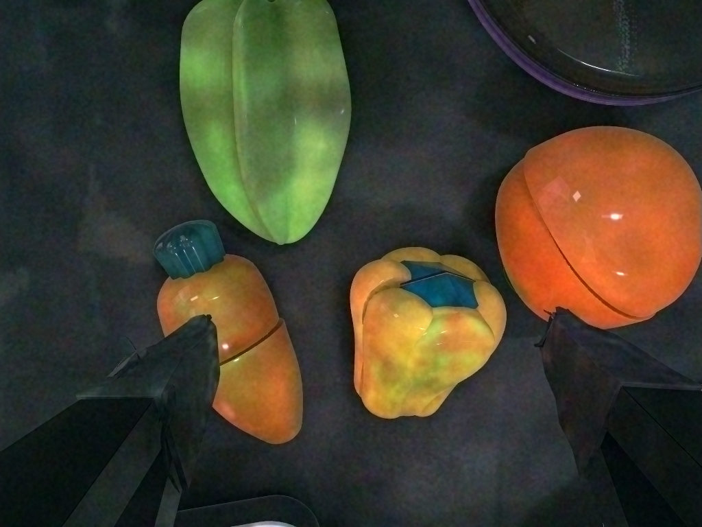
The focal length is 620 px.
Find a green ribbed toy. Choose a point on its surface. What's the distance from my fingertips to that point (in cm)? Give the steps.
Where the fingertips would meet: at (378, 319), depth ≈ 11.9 cm
Green ribbed toy: at (282, 99), depth ≈ 17.2 cm
Ahead = object depth − fingertip depth = 17.2 − 11.9 = 5.3 cm
Right of the fingertips ≈ -2.4 cm
Down from the fingertips ≈ -5.6 cm
Straight-line distance = √(ahead² + right² + down²) = √(5.3² + (-2.4)² + (-5.6)²) = 8.1 cm
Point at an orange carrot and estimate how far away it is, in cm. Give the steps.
Position in the image: (235, 311)
Opposite edges: (164, 232), (297, 432)
Span in pixels = √((297 − 164)² + (432 − 232)²) = 240 px
Physical span ≈ 8.3 cm
Distance = focal length × physical span / span in pixels = 620 × 8.3 / 240 = 21.4 cm
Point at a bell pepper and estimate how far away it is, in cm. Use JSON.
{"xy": [400, 314], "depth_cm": 18.0}
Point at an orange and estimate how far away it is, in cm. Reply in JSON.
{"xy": [613, 199], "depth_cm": 15.9}
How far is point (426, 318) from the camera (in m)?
0.18
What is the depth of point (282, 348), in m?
0.21
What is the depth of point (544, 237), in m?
0.17
